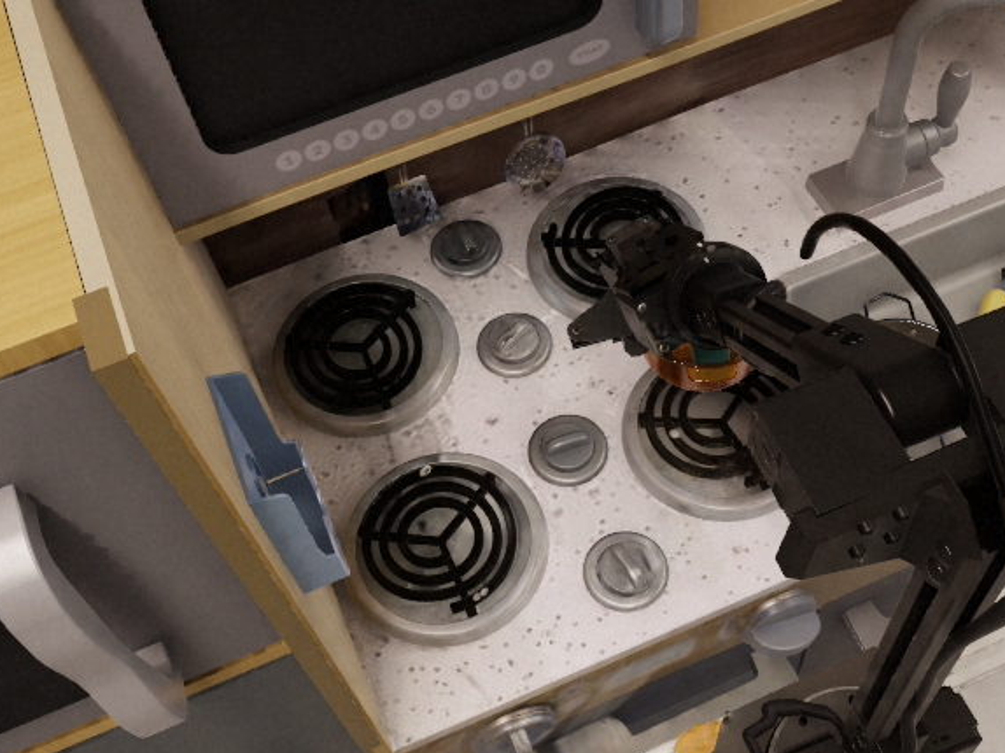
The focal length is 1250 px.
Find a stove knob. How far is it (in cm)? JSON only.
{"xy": [615, 566], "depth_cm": 78.9}
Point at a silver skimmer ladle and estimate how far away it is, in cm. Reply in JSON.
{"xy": [520, 147], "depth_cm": 87.4}
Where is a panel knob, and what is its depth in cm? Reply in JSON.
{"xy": [787, 626], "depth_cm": 83.0}
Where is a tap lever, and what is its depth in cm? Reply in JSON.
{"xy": [951, 102], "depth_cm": 88.0}
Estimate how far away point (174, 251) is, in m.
0.625
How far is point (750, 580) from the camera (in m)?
0.789
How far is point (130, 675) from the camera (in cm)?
48.3
